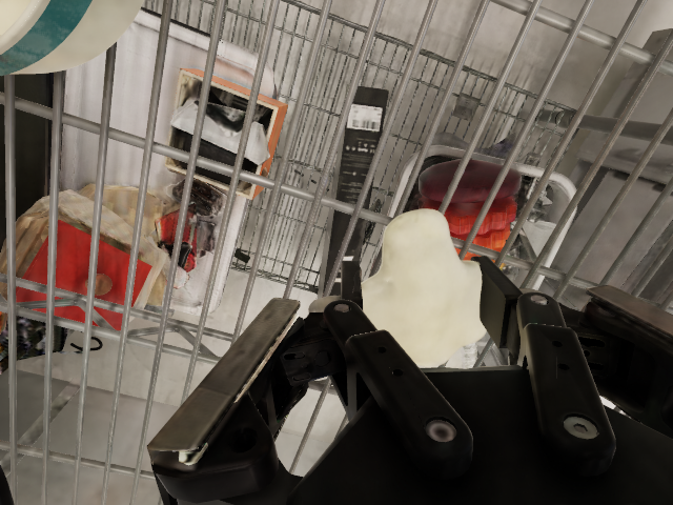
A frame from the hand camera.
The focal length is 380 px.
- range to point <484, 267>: 6.0 inches
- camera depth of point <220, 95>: 20.9 inches
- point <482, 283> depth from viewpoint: 6.0 inches
